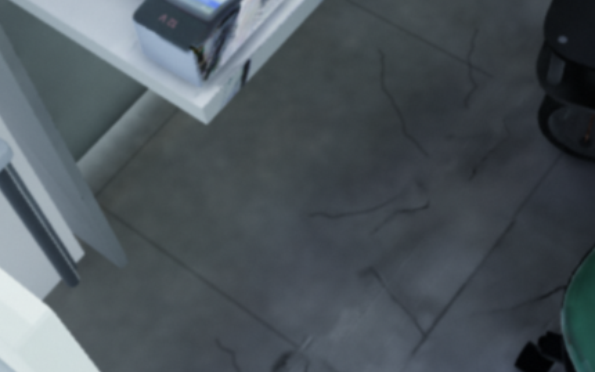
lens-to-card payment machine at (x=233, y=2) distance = 2.9 ft.
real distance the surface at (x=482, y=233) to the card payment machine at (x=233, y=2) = 3.2 ft.
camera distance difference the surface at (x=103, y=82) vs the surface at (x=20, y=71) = 1.8 ft.
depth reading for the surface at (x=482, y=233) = 5.7 ft.
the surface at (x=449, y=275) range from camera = 5.6 ft.
